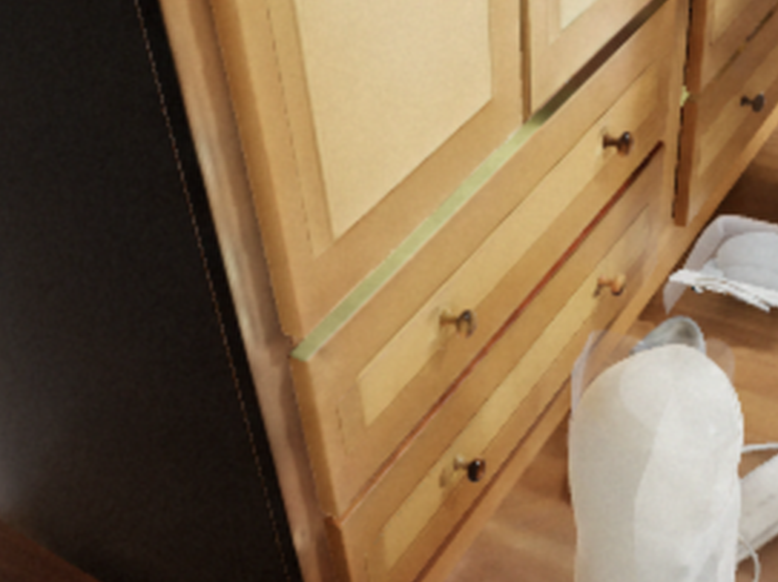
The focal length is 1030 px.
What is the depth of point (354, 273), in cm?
83.3
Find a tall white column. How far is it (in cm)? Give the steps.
Pixel: (667, 534)
Edge pixels: (574, 560), (734, 573)
Apparent size = √((734 - 574)² + (573 - 560)²) = 161 px
Physical size ≈ 13.3 cm
Depth = focal length · physical size / apparent size = 1030 · 13.3 / 161 = 85.1 cm
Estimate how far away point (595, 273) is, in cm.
128.5
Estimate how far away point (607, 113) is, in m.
1.164
